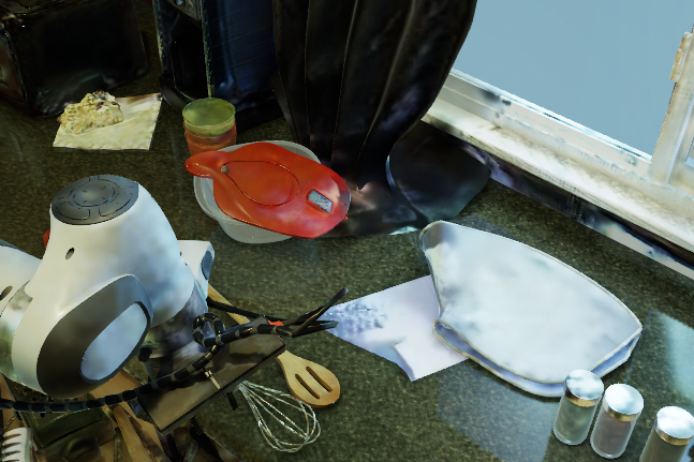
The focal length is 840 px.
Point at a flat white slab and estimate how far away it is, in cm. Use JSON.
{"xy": [517, 308], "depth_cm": 115.2}
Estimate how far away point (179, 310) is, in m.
0.758
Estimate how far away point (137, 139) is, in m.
1.414
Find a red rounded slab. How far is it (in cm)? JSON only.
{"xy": [286, 180], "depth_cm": 120.1}
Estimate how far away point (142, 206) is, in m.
0.687
